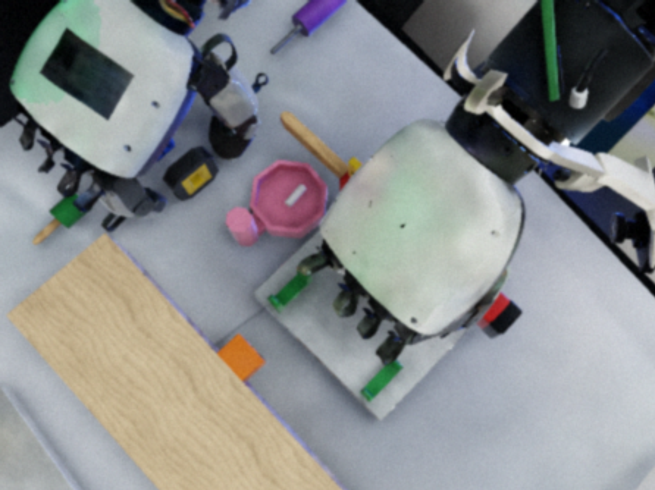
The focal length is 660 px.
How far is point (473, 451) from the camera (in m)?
0.48
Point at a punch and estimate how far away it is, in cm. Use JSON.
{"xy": [307, 16], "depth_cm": 52.9}
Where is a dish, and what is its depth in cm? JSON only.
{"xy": [281, 182], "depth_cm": 51.4}
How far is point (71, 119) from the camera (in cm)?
37.3
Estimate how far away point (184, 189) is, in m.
0.49
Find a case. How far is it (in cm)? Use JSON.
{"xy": [182, 380], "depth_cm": 43.8}
